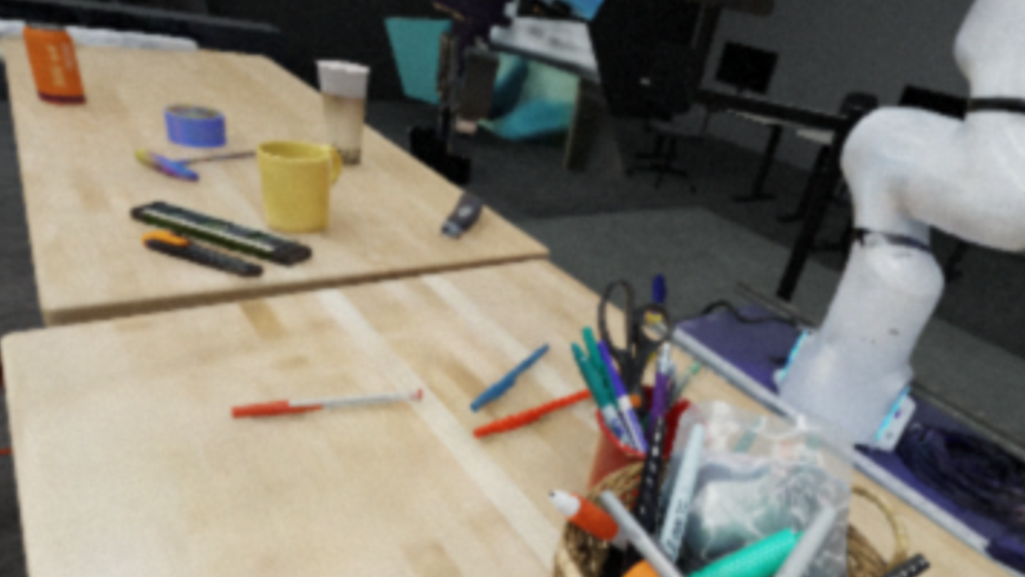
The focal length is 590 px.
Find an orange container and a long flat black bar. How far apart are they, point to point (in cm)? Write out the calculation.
Orange container: at (53, 62), depth ≈ 100.9 cm
Long flat black bar: at (171, 217), depth ≈ 72.1 cm
Offset in the image plane ≈ 52.4 cm
Depth offset = 100.9 - 72.1 = 28.8 cm
Total distance = √(offset in the image plane² + depth offset²) = √(52.4² + 28.8²) = 59.8 cm
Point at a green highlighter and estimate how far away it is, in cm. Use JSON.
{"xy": [743, 569], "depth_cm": 30.3}
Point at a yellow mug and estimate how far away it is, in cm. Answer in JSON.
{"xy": [290, 206], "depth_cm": 76.8}
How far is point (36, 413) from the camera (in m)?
0.442
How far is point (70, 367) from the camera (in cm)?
49.1
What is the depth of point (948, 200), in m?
0.607
